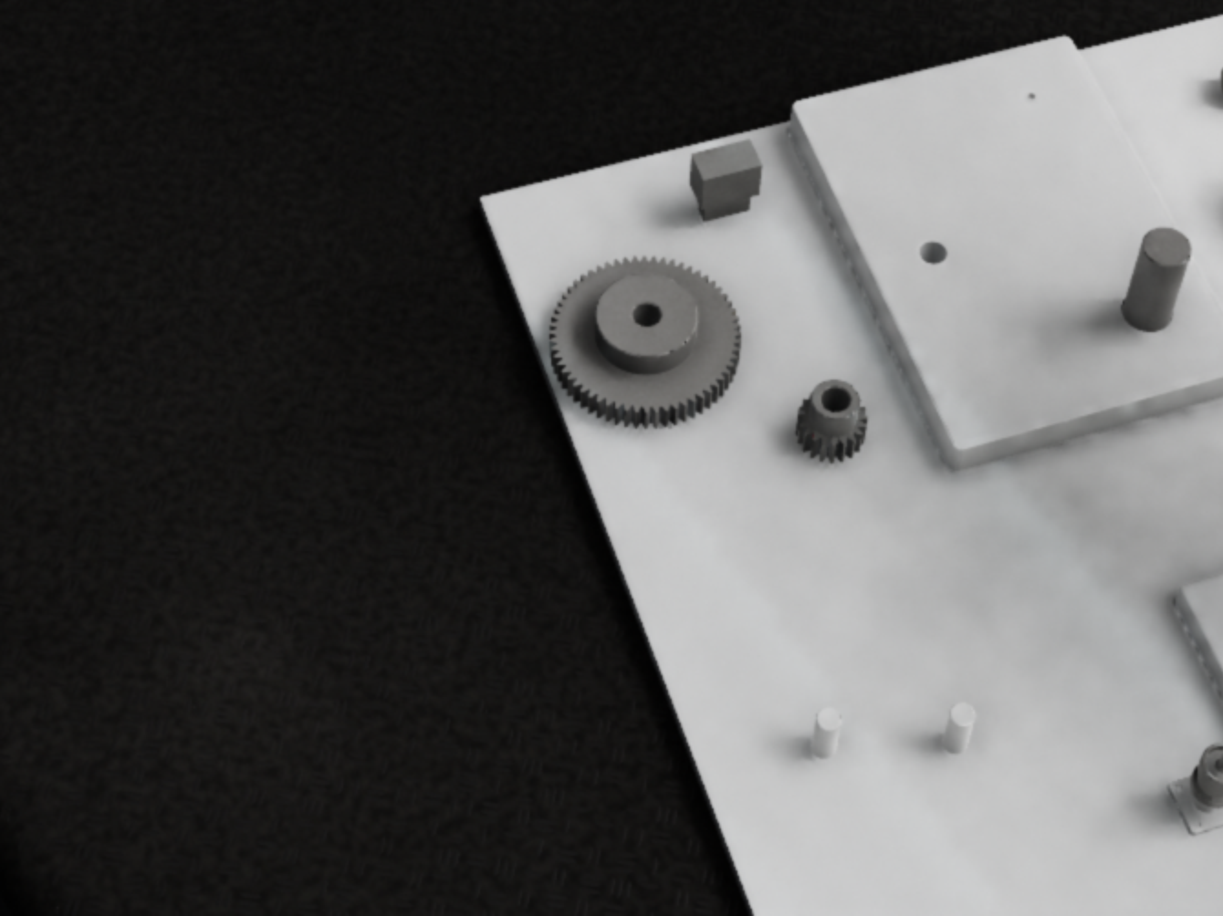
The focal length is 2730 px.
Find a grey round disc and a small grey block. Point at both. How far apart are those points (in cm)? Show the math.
Grey round disc: pixel (665, 347), depth ≈ 87.1 cm
Small grey block: pixel (710, 168), depth ≈ 90.6 cm
Difference in the image plane ≈ 6.1 cm
Depth difference = 90.6 − 87.1 = 3.5 cm
Total distance = √(difference in the image plane² + depth difference²) = √(6.1² + 3.5²) = 7.0 cm
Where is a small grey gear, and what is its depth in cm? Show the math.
Pixel: (840, 424)
Edge pixels: (831, 379), (831, 463)
Size in pixels = 463 − 379 = 84 px
Actual size ≈ 2.7 cm
Depth = focal length × actual size / size in pixels = 2730 × 2.7 / 84 = 87.8 cm
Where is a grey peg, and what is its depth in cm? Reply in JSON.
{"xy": [1170, 254], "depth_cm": 86.5}
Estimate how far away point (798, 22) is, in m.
0.990
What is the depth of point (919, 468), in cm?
87.3
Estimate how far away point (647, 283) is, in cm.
88.6
